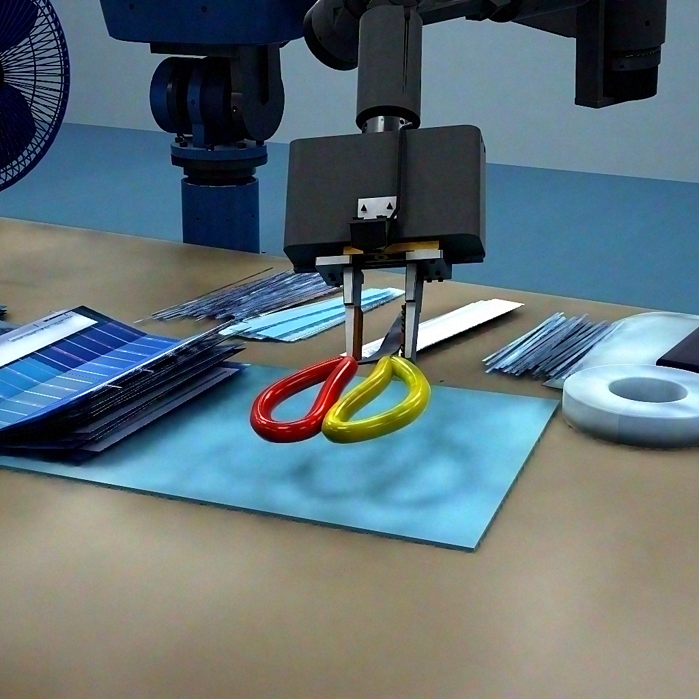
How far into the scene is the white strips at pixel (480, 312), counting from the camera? 113.7 centimetres.
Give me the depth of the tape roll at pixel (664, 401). 92.2 centimetres.
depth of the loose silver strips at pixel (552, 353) 101.8 centimetres.
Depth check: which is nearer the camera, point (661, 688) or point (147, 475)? Point (661, 688).
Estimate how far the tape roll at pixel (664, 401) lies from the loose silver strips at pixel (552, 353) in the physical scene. 12.2 centimetres.
